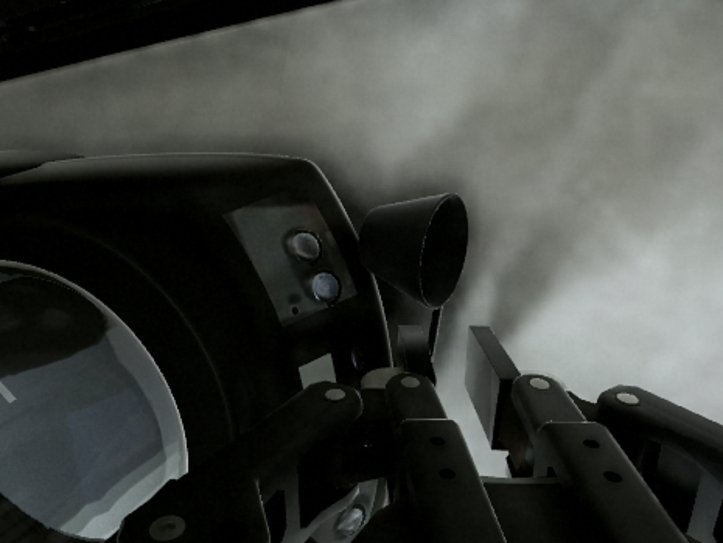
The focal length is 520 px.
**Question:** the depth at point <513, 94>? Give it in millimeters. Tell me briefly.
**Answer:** 156mm or so.

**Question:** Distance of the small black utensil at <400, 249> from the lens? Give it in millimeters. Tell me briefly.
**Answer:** The camera is 147mm from the small black utensil at <400, 249>.

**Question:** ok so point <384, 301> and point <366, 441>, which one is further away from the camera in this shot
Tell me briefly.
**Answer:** Probably point <384, 301>.

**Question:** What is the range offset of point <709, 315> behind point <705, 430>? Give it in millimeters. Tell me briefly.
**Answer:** Point <709, 315> sits 50mm further back.

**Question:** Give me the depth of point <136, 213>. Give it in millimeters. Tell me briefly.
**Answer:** Close to 150mm.

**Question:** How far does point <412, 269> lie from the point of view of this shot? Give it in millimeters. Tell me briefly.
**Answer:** That's 144mm.

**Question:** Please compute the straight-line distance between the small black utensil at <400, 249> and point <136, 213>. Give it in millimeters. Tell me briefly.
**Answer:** Just about 77mm.

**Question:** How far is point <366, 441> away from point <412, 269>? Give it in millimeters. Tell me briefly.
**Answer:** It's about 49mm.

